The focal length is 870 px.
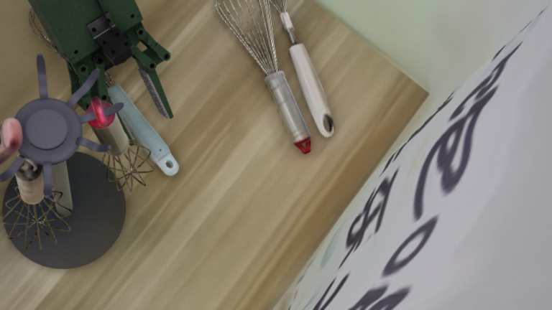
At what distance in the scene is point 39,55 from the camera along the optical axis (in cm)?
63.6

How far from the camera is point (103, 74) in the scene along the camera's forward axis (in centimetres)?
93.7

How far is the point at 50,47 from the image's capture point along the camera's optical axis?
3.408ft

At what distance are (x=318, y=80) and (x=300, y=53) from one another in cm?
4.1

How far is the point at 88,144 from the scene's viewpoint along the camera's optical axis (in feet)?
2.099

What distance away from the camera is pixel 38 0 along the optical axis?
0.856 metres

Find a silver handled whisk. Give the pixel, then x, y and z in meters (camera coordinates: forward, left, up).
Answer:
[286,112], at (1.080, -0.013, 0.053)

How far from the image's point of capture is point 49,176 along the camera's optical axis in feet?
2.069

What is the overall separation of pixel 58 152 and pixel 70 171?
39.7 centimetres

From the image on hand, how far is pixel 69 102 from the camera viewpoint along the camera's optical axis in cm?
64.6

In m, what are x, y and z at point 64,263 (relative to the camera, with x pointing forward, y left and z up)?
(1.002, 0.245, -0.126)

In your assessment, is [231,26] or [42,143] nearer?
[42,143]

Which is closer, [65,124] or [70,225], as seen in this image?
[65,124]

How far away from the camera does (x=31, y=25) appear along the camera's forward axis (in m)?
1.038

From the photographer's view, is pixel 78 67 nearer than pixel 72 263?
Yes

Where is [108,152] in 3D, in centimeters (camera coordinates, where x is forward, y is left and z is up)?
(75.1, 14.6, 0.2)

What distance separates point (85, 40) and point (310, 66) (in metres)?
0.311

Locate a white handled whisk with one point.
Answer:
(310,83)

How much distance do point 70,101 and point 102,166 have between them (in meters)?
0.399
